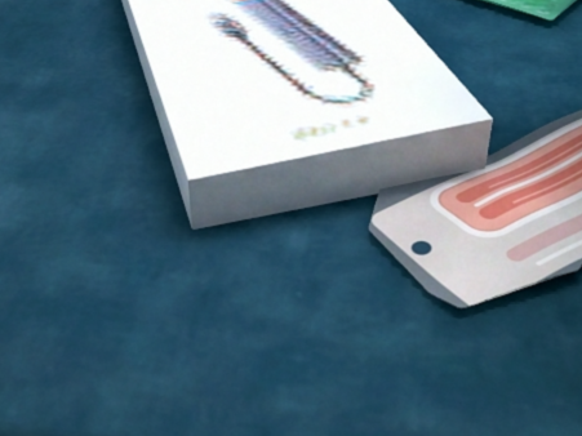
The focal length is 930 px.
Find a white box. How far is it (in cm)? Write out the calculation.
Position in the image: (283, 23)
Edges: (151, 95), (424, 42)
Apparent span = √((424 - 151)² + (95 - 42)²) = 278 px
Actual span ≈ 11.1 cm
Depth = focal length · actual span / apparent span = 930 · 11.1 / 278 = 37.1 cm
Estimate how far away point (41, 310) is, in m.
0.290
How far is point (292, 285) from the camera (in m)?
0.296
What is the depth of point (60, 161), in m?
0.353
